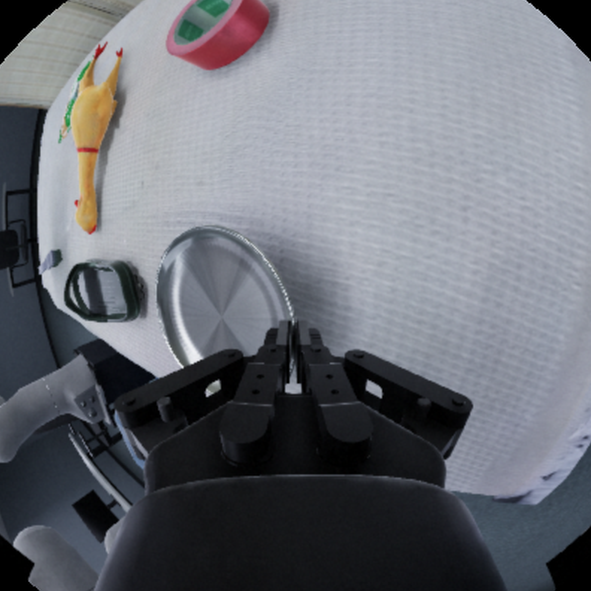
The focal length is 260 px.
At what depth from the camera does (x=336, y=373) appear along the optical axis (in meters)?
0.087

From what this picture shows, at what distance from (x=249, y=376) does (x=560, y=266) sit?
0.690ft

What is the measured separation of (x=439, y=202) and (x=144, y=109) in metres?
0.366

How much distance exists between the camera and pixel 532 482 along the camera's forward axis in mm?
144

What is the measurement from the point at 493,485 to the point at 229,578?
12.20 inches

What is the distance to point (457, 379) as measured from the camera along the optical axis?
17.1 centimetres

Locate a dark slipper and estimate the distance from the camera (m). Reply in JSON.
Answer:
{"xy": [90, 279], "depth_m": 0.377}

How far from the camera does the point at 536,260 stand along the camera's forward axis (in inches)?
5.02

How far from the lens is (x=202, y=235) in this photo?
0.569ft

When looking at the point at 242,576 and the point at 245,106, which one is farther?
the point at 245,106

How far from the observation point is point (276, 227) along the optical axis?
0.689 ft

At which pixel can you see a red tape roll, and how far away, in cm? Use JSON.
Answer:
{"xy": [211, 44], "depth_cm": 15.2}

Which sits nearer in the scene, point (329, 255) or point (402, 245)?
point (402, 245)

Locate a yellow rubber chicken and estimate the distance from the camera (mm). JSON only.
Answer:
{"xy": [91, 133], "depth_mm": 260}

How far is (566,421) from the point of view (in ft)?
0.410

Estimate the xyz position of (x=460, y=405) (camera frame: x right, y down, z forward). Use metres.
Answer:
(0.056, 0.036, 0.071)

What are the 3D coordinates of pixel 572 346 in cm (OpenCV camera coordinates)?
(21.4, 3.6, 12.0)

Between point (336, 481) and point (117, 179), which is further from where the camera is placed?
point (117, 179)

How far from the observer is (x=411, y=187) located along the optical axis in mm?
159

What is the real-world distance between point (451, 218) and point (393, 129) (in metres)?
0.075
